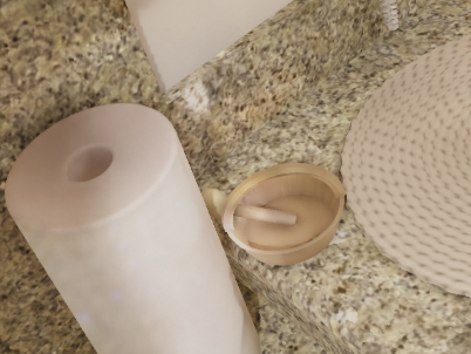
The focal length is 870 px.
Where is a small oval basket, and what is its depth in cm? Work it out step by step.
Position in the image: (289, 192)
Opposite edges: (246, 251), (327, 170)
Apparent size = sqrt((327 - 246)^2 + (251 - 170)^2) = 115 px
Actual size ≈ 10.2 cm
Depth = focal length * actual size / apparent size = 870 * 10.2 / 115 = 77.2 cm
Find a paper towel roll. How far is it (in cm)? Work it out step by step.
Position in the image: (182, 291)
Opposite edges: (71, 310), (212, 222)
Apparent size = sqrt((212 - 71)^2 + (310 - 222)^2) = 166 px
Actual size ≈ 14.2 cm
Depth = focal length * actual size / apparent size = 870 * 14.2 / 166 = 74.4 cm
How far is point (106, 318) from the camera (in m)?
0.733
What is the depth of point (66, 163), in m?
0.717
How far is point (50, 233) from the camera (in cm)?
66.5
